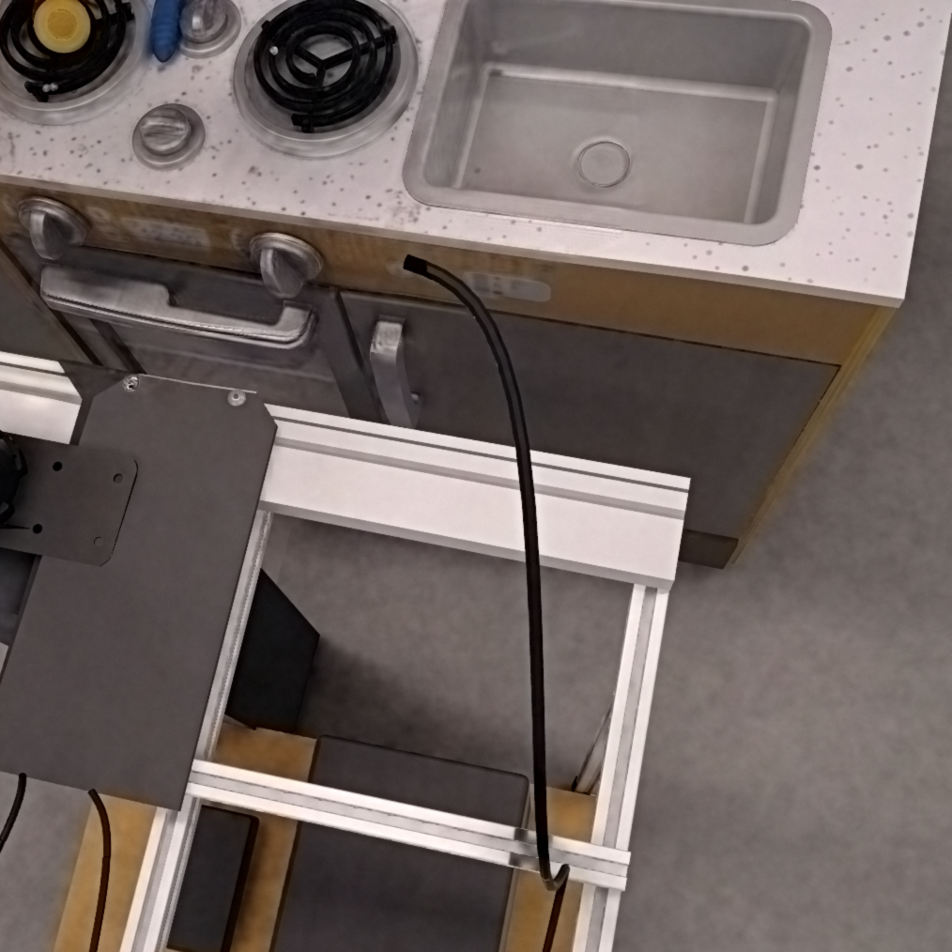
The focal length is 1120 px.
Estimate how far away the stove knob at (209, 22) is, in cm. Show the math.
Physical span: about 3.7 cm
Edges: (178, 22), (228, 22)
Span in pixels = 228 - 178 = 50 px
Depth = focal length * physical span / span in pixels = 1120 * 3.7 / 50 = 82.9 cm
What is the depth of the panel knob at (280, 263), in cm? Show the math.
Physical span: about 3.6 cm
Edges: (263, 280), (299, 246)
Span in pixels = sqrt((299 - 263)^2 + (280 - 246)^2) = 50 px
Depth = focal length * physical span / span in pixels = 1120 * 3.6 / 50 = 80.6 cm
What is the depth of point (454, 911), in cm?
78.2
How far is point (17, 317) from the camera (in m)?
1.094
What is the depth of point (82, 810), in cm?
133.4
